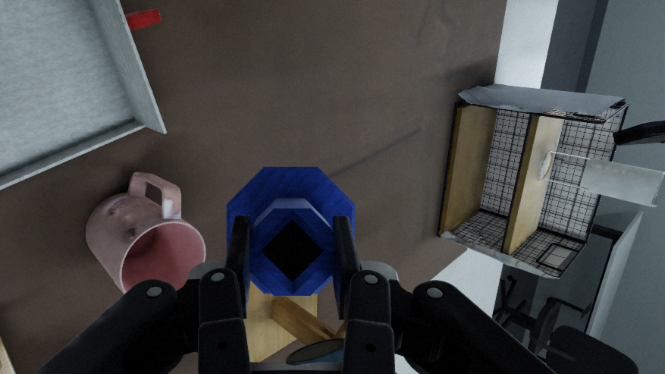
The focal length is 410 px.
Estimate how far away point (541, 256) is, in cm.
84.6
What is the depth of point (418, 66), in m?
0.694
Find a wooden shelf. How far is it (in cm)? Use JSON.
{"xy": [513, 225], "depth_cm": 81.3}
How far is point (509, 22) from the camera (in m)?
0.888
